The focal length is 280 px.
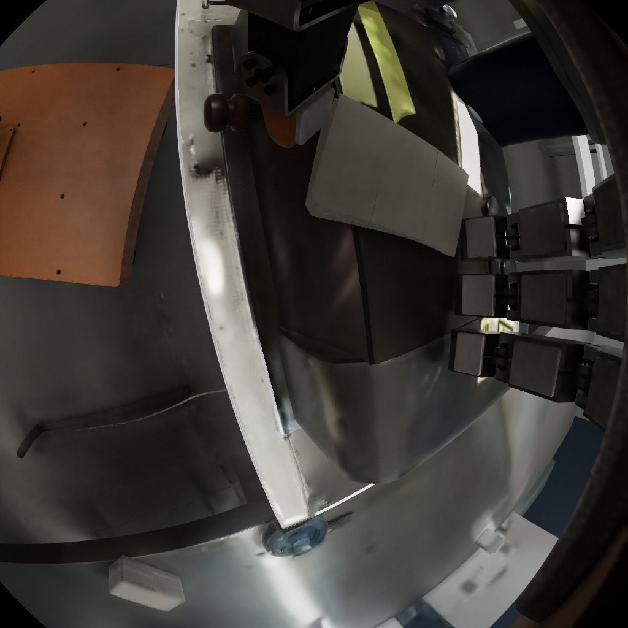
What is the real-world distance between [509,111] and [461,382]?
0.792 feet

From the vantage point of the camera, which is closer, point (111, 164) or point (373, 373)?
point (373, 373)

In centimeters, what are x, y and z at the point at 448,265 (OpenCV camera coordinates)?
(9.4, -3.4, 18.2)

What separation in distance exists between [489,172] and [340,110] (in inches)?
6.56

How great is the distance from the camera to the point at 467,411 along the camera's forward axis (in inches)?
9.06

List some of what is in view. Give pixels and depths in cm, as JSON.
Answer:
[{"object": "blue handwheel", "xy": [315, 526], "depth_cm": 36.4}, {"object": "grey block", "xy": [136, 580], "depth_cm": 23.1}, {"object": "reddish-brown knob", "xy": [213, 122], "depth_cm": 17.0}]

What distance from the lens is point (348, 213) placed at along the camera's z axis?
0.434 ft

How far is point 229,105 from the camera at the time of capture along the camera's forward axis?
170 millimetres

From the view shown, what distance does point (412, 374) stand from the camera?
18.1 centimetres

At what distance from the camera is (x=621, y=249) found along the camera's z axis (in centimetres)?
6.4

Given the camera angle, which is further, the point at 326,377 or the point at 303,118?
the point at 326,377

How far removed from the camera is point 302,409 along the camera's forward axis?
0.267 m

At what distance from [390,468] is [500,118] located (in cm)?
31.5

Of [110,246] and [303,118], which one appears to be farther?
[110,246]

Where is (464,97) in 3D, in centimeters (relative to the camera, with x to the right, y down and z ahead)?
(12.8, -18.5, 16.8)

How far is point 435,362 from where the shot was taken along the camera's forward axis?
191 millimetres

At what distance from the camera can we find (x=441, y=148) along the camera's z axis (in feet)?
0.545

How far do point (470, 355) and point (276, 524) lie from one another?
1.258 feet
